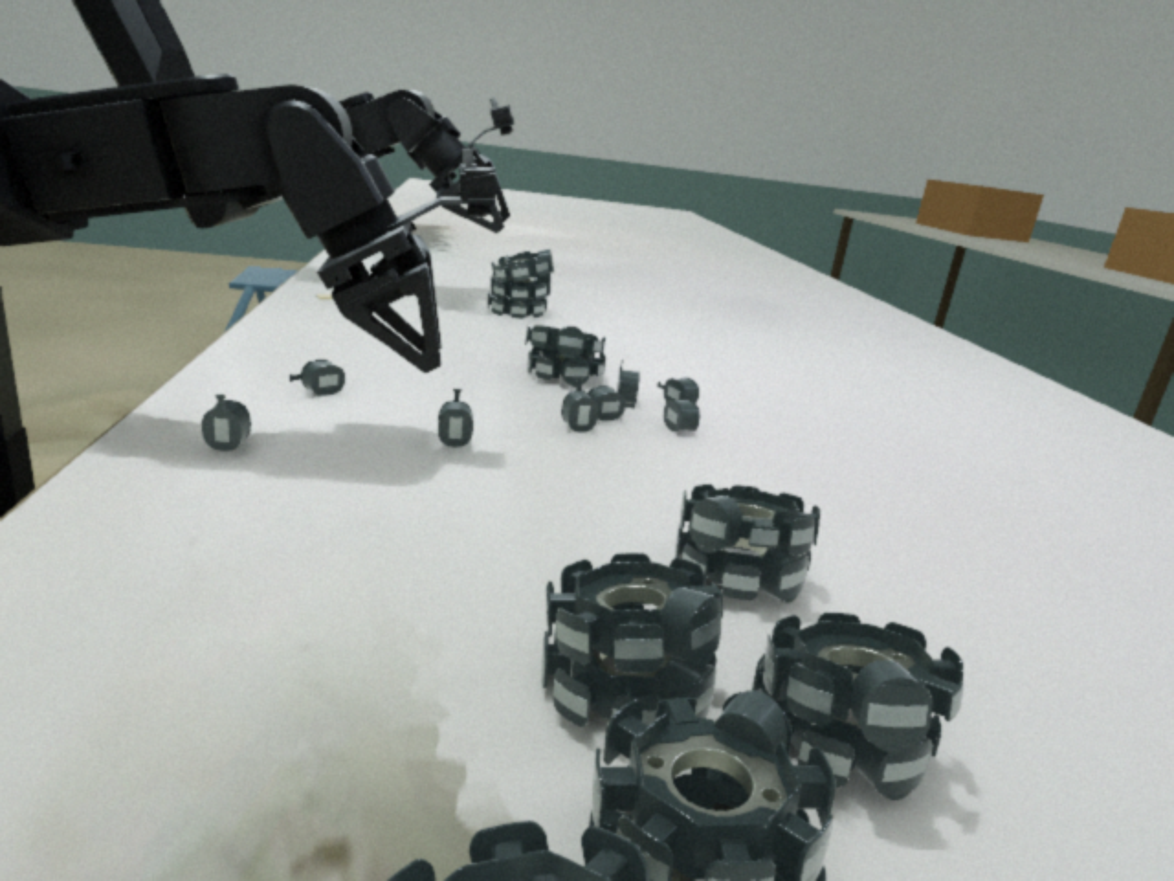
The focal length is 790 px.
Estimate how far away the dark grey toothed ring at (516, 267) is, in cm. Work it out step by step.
True size ≈ 8.2 cm
Edges: (493, 272), (552, 260)
Apparent size = √((552 - 493)² + (272 - 260)²) = 60 px
Distance from the camera = focal length × true size / apparent size = 790 × 8.2 / 60 = 108.0 cm
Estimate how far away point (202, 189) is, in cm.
51.7
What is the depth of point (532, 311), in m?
1.098
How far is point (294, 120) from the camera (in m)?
0.500
